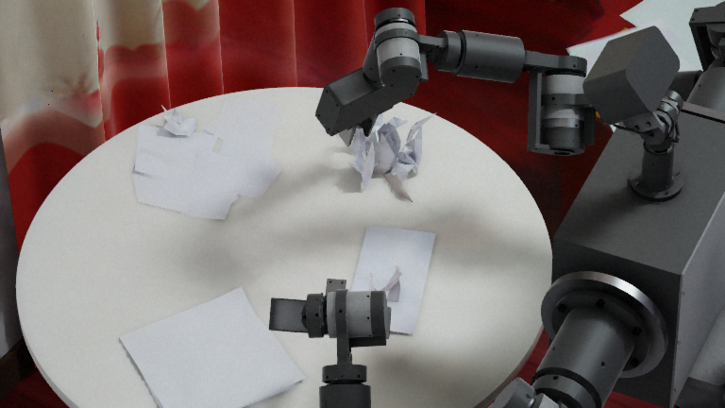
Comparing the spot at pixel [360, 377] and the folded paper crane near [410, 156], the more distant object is the folded paper crane near [410, 156].
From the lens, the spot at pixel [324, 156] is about 4.21 metres away.
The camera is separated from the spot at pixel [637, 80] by 3.32 metres.
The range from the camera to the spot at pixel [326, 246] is 4.07 metres.
